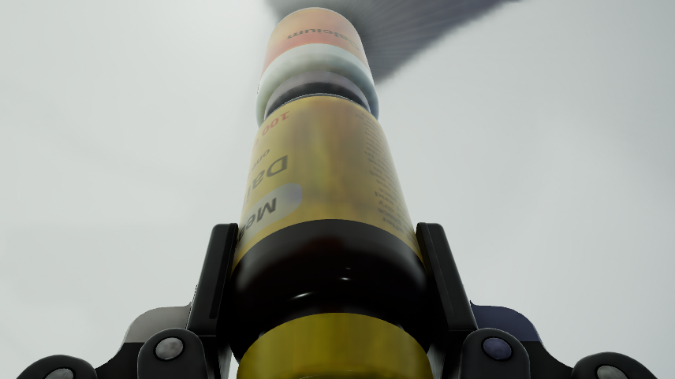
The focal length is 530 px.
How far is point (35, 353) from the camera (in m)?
0.393
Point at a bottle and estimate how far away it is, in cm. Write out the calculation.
Position in the image: (293, 43)
Edges: (261, 69), (368, 62)
Size in pixels = √((368 - 261)² + (69 - 62)²) = 107 px
Actual size ≈ 4.5 cm
Depth = focal length × actual size / size in pixels = 530 × 4.5 / 107 = 22.3 cm
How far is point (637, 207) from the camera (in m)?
0.338
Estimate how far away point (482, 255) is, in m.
0.355
